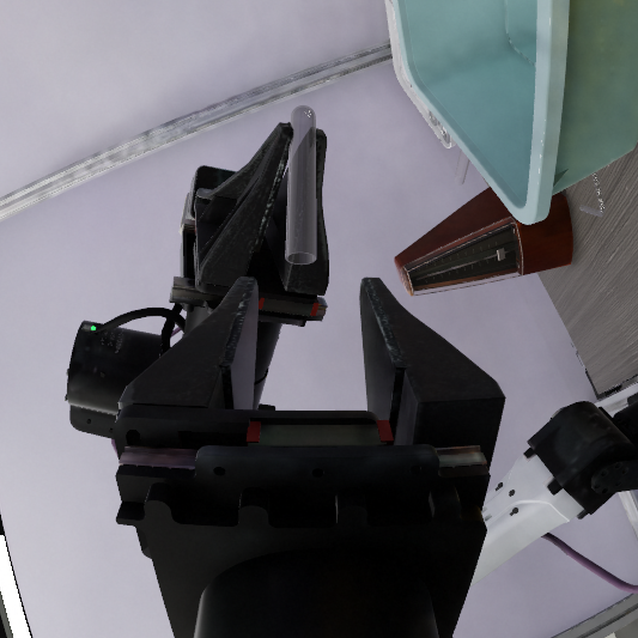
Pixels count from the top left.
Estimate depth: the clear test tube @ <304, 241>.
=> Close to 21.4 cm.
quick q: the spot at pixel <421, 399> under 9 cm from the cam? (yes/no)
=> No.
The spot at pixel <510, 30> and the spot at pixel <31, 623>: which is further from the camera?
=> Looks like the spot at pixel <31, 623>.
